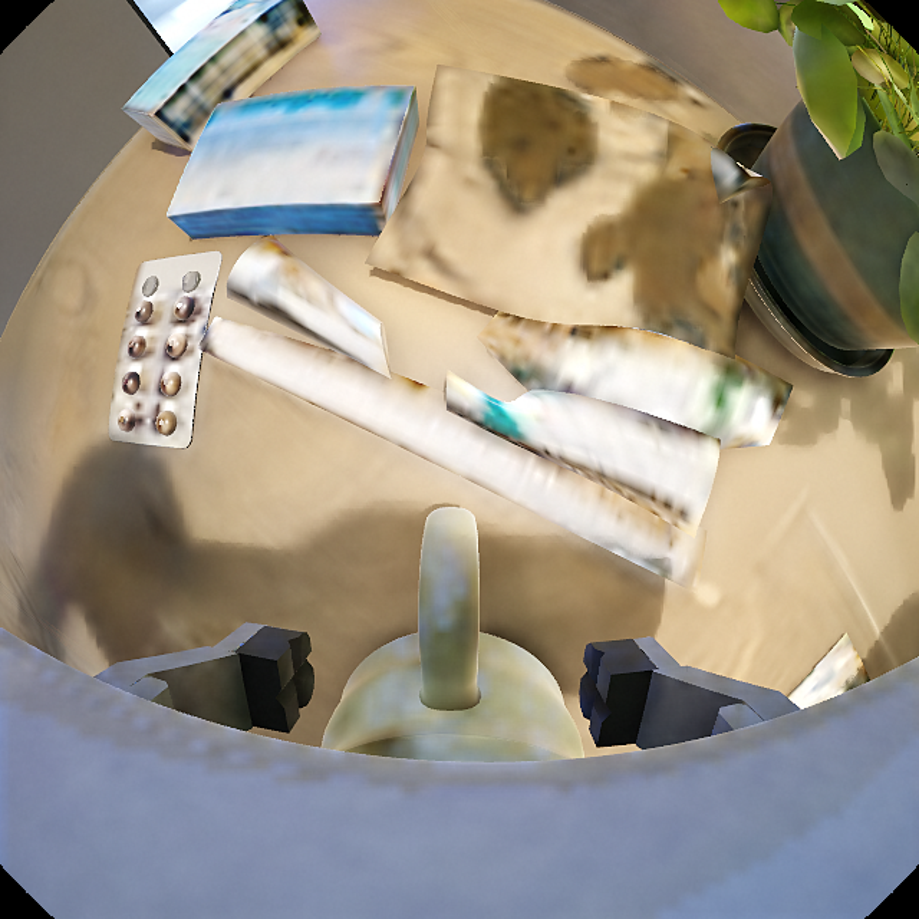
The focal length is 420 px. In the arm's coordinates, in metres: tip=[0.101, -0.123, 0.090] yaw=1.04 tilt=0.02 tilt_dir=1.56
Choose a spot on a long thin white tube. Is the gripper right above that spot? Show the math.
Long thin white tube: at (282, 359)
Spot straight below the gripper: (447, 650)
Error right in the image ≈ -0.072 m
Error up in the image ≈ 0.084 m
Image right, in the arm's axes = (cos(yaw), sin(yaw)) = (cos(1.04), sin(1.04)) = (0.506, 0.862)
Image up, in the arm's axes = (-sin(yaw), cos(yaw)) = (-0.862, 0.506)
Move = error right × image right + error up × image up = -0.072 × (0.506, 0.862) + 0.084 × (-0.862, 0.506) = (-0.109, -0.020) m
Goal = tip + move = (0.101, -0.123) + (-0.109, -0.020) = (-0.008, -0.143) m
Distance to move = √((-0.109)² + (-0.020)²) = 0.111 m
Lined up (within 0.02 m)? 0.111 ≥ 0.02, so no
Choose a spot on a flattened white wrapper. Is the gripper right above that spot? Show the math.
Flattened white wrapper: at (524, 346)
Spot straight below the gripper: (447, 650)
Error right in the image ≈ 0.026 m
Error up in the image ≈ 0.088 m
Image right, in the arm's axes = (cos(yaw), sin(yaw)) = (cos(1.04), sin(1.04)) = (0.506, 0.862)
Image up, in the arm's axes = (-sin(yaw), cos(yaw)) = (-0.862, 0.506)
Move = error right × image right + error up × image up = 0.026 × (0.506, 0.862) + 0.088 × (-0.862, 0.506) = (-0.063, 0.067) m
Goal = tip + move = (0.101, -0.123) + (-0.063, 0.067) = (0.038, -0.056) m
Distance to move = √((-0.063)² + 0.067²) = 0.092 m
Lined up (within 0.02 m)? 0.092 ≥ 0.02, so no
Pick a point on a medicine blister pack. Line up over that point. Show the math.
Medicine blister pack: at (160, 285)
Spot straight below the gripper: (447, 650)
Error right in the image ≈ -0.150 m
Error up in the image ≈ 0.130 m
Image right, in the arm's axes = (cos(yaw), sin(yaw)) = (cos(1.04), sin(1.04)) = (0.506, 0.862)
Image up, in the arm's axes = (-sin(yaw), cos(yaw)) = (-0.862, 0.506)
Move = error right × image right + error up × image up = -0.150 × (0.506, 0.862) + 0.130 × (-0.862, 0.506) = (-0.188, -0.064) m
Goal = tip + move = (0.101, -0.123) + (-0.188, -0.064) = (-0.087, -0.187) m
Distance to move = √((-0.188)² + (-0.064)²) = 0.199 m
Lined up before moving (within 0.02 m)? 0.199 ≥ 0.02, so no
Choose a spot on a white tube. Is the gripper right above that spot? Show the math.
White tube: at (608, 432)
Spot straight below the gripper: (447, 650)
Error right in the image ≈ 0.057 m
Error up in the image ≈ 0.057 m
Image right, in the arm's axes = (cos(yaw), sin(yaw)) = (cos(1.04), sin(1.04)) = (0.506, 0.862)
Image up, in the arm's axes = (-sin(yaw), cos(yaw)) = (-0.862, 0.506)
Move = error right × image right + error up × image up = 0.057 × (0.506, 0.862) + 0.057 × (-0.862, 0.506) = (-0.020, 0.078) m
Goal = tip + move = (0.101, -0.123) + (-0.020, 0.078) = (0.081, -0.045) m
Distance to move = √((-0.020)² + 0.078²) = 0.081 m
Lined up (within 0.02 m)? 0.081 ≥ 0.02, so no
